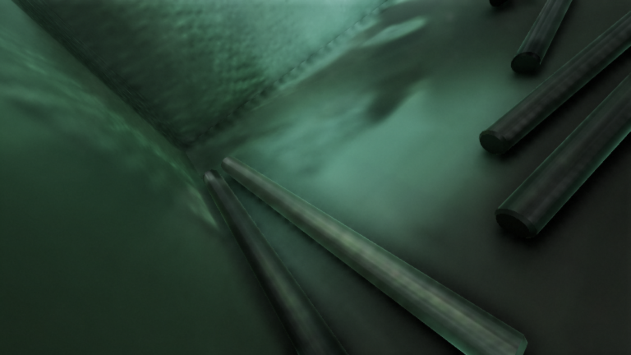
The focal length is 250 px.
[request] The spot at pixel (x=338, y=169) further away than the metal rod at (x=270, y=265)? Write 1 for yes and 0 for no.
[reply] 1
[request] Tell me the distance from the viewpoint to the spot at pixel (x=546, y=165). I need it in m.
[reply] about 0.043 m
[request] Find the real distance, not the image one, between the spot at pixel (x=338, y=169) and the metal rod at (x=270, y=265). I need it in m.
[reply] about 0.034 m
